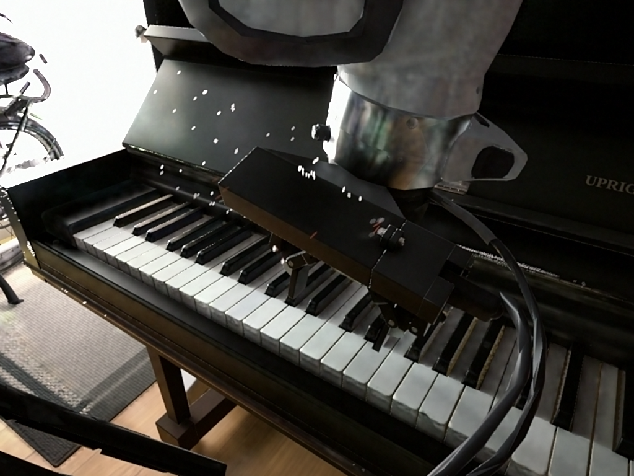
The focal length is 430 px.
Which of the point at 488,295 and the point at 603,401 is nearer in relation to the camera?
the point at 488,295

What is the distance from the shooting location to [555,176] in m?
0.405

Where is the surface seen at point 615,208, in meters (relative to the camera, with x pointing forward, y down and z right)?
(0.377, -0.026, 0.264)

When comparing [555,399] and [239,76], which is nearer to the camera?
[555,399]

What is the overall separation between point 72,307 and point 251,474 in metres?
0.963

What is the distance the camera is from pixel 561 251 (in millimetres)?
384

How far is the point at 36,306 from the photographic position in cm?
157.9

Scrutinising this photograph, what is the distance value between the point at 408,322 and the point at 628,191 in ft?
0.765

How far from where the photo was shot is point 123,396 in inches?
48.91

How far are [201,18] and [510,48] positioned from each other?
378mm

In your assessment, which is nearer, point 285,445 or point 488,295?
point 488,295

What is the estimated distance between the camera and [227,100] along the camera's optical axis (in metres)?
0.613

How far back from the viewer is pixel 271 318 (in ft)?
1.430

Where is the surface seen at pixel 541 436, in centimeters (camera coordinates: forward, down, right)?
(32.4, 15.0, 17.1)

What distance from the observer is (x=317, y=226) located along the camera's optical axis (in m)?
0.222

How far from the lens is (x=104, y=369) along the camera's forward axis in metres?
1.328

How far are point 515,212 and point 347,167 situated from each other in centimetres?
21.1
